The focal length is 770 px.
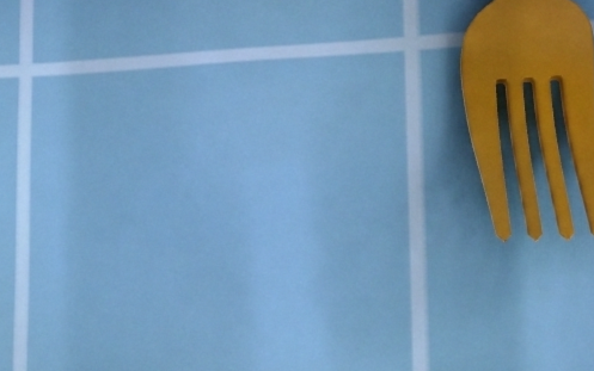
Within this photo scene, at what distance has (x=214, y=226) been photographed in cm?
15.6

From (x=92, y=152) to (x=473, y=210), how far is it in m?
0.079

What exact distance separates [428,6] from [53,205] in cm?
8.8

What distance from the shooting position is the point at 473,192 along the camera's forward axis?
151 mm

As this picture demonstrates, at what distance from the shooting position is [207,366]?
15.3 centimetres

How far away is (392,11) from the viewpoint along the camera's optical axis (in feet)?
0.522

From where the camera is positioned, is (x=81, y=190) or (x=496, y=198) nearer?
(x=496, y=198)

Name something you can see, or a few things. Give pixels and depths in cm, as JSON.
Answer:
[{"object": "orange fork", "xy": [503, 48], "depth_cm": 15.0}]

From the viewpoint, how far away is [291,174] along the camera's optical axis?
0.156 metres

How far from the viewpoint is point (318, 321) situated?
0.500 ft

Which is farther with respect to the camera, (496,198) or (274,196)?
(274,196)

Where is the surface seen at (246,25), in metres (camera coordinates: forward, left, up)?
(0.162, 0.010, 0.033)

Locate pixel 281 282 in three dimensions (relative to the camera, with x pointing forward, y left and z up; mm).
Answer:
(154, 3, -19)

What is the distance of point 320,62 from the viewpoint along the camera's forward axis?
0.520 feet

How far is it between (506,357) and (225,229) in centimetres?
5.9

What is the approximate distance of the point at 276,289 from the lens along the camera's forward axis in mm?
153
